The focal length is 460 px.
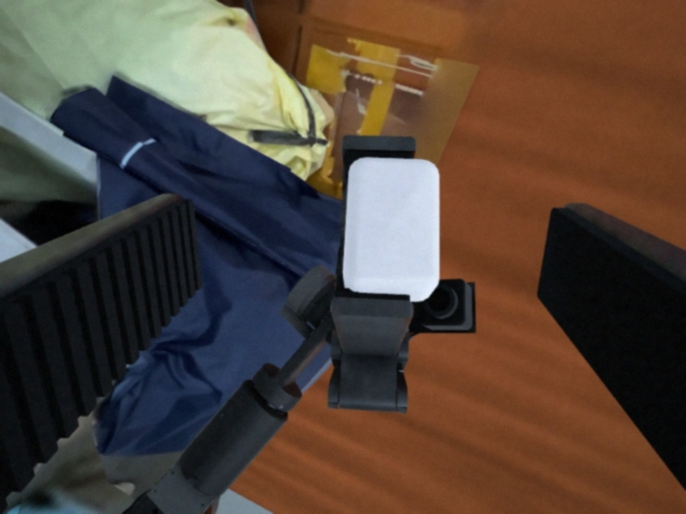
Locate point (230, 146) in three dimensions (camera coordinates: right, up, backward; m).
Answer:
(-0.184, 0.180, -0.747)

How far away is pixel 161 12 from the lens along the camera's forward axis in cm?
70.1

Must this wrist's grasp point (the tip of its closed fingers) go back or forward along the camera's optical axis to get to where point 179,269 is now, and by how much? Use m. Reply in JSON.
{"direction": "back", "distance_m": 0.020}

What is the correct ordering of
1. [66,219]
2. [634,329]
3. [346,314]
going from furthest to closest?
[66,219] > [346,314] > [634,329]

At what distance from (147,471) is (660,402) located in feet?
2.519

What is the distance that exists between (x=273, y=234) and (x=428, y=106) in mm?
423

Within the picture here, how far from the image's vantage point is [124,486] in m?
0.676

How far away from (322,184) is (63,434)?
0.970 meters

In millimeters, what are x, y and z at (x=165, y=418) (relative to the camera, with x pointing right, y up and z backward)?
(-249, -226, -644)

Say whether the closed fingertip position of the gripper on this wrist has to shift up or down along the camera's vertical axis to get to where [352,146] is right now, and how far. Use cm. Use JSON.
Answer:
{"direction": "up", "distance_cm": 2.6}

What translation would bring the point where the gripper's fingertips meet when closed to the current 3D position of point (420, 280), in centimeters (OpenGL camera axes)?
(1.4, -1.2, -0.9)

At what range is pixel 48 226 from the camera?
60.1 cm

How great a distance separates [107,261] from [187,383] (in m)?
0.600

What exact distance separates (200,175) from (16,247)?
24.9 cm

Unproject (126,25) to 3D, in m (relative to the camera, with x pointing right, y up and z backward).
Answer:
(-0.322, 0.344, -0.681)

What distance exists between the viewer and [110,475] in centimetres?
65.8

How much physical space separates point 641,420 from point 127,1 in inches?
33.05

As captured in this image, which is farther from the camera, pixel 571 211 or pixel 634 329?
pixel 571 211

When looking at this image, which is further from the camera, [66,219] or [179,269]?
[66,219]

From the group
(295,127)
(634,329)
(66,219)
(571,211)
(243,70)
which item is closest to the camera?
(634,329)

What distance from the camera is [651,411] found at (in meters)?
0.058

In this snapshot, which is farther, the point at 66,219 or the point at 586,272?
the point at 66,219

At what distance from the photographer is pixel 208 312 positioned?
0.592m

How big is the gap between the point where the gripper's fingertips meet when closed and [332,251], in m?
0.615

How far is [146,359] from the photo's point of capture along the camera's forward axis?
57.7 cm

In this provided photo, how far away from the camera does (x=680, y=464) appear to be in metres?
0.053

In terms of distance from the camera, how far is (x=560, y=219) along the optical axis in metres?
0.088
